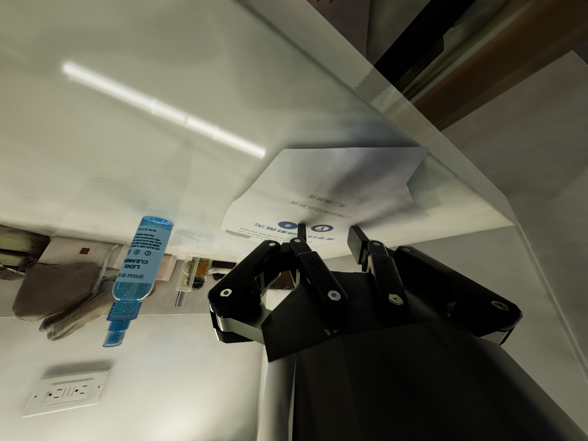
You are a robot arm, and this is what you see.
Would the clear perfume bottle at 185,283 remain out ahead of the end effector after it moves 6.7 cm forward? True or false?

True.

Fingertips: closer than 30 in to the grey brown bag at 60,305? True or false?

True.

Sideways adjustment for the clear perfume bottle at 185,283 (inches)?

Left: 11.5 in.

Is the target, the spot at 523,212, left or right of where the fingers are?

Right.

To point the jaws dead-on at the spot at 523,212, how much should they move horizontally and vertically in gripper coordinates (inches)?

Right: 8.0 in / up: 0.7 in.

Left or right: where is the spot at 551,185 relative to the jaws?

Right.

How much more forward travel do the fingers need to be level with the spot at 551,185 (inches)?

0.6 in.

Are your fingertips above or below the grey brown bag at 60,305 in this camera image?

Above.

